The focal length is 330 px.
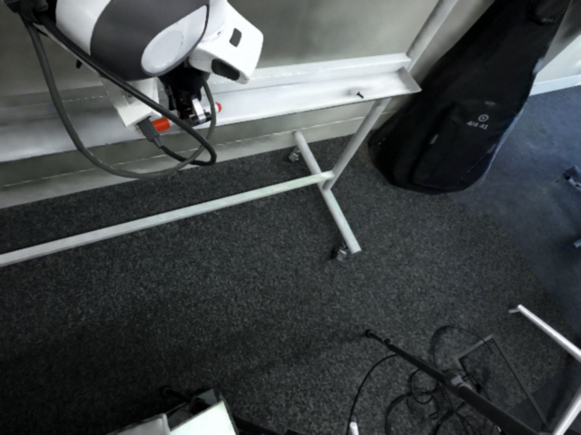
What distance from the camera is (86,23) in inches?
8.16

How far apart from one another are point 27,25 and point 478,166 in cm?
144.4

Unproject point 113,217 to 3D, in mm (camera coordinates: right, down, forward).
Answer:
(-601, -2, 1112)

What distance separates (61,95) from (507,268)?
1634 millimetres

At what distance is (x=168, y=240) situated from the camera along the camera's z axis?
1.121 metres

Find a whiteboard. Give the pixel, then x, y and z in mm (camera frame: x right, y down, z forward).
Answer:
(260, 99), at (-56, -219, 605)

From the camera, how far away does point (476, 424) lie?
1.099m

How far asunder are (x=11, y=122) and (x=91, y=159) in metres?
0.325

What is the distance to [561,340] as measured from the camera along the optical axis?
121.1cm

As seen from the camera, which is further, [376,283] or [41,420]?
[376,283]

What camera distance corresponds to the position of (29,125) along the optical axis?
1.565 ft

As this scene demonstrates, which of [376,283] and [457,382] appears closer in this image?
[457,382]

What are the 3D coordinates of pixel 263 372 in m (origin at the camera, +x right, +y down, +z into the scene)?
(-0.083, 0.480, 1.014)

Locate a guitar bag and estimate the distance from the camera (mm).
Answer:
(434, 127), 1209 mm

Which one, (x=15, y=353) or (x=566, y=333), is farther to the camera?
(x=566, y=333)

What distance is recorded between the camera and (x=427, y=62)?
4.242ft

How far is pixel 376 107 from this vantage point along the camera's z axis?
85.8 cm

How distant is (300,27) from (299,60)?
113 mm

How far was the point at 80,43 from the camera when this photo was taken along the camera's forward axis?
0.218 meters
